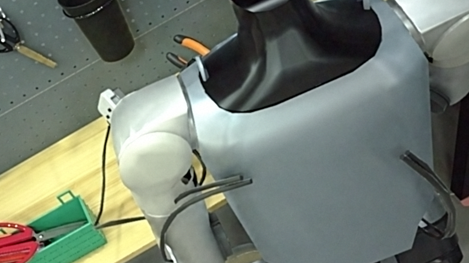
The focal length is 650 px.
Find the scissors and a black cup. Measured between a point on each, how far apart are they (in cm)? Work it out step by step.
Scissors: at (9, 48), depth ≈ 99.1 cm
Black cup: at (107, 40), depth ≈ 95.6 cm
Difference across the image ≈ 15.4 cm
Depth difference = 99.1 − 95.6 = 3.5 cm
Total distance = √(difference across the image² + depth difference²) = √(15.4² + 3.5²) = 15.8 cm
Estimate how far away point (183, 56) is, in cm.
119.9
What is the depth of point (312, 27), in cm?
50.7
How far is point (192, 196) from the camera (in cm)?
63.8
